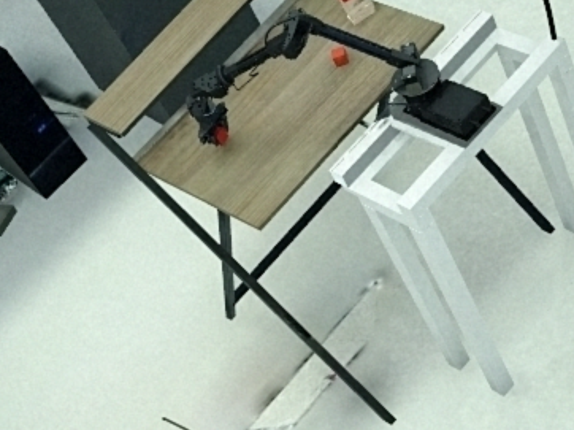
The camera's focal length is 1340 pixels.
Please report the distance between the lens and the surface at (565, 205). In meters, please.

3.33 m

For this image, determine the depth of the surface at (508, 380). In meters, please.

3.17 m

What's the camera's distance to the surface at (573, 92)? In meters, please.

2.93 m

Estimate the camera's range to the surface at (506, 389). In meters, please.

3.18 m

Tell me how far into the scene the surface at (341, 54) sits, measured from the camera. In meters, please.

3.02 m

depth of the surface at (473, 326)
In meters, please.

2.99 m

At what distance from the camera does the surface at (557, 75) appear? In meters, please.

2.89 m

